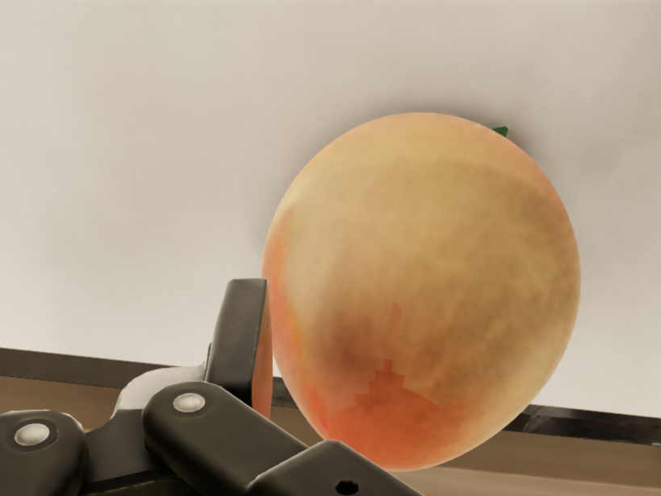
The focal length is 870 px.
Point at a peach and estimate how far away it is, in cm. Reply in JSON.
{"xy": [468, 283], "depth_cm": 16.3}
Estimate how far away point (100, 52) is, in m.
0.196
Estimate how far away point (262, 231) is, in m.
0.237
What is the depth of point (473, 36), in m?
0.190
